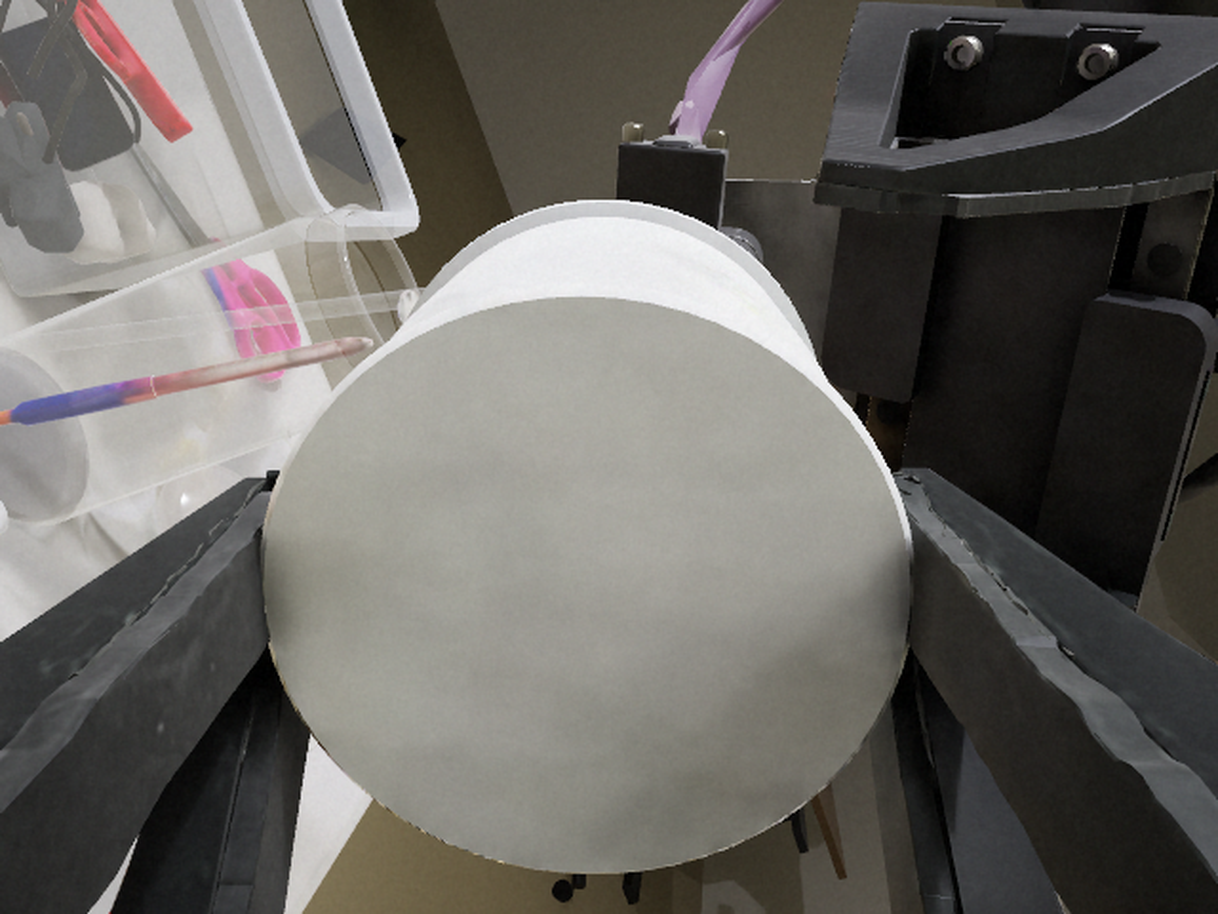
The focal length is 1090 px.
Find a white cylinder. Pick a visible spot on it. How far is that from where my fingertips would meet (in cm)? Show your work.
Where the fingertips would meet: pixel (588, 529), depth ≈ 9.5 cm
White cylinder: pixel (644, 518), depth ≈ 7.8 cm
Ahead = object depth − fingertip depth = 7.8 − 9.5 = -1.7 cm
Right of the fingertips ≈ 0.4 cm
Down from the fingertips ≈ -0.2 cm
Total distance = √(ahead² + right² + down²) = √((-1.7)² + 0.4² + (-0.2)²) = 1.8 cm
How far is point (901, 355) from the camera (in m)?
0.213
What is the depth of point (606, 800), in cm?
8.7
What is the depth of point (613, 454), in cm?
7.6
